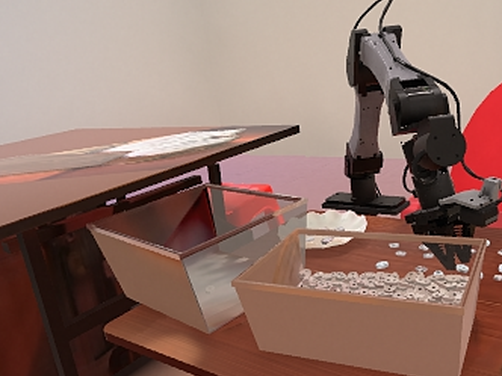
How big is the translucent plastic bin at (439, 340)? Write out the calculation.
Physical span ≈ 29.8 cm
Edges: (242, 273), (474, 312)
Span in pixels = √((474 − 242)² + (312 − 273)²) = 235 px
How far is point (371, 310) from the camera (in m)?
0.56
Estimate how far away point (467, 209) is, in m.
0.68
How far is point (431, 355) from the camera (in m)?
0.56
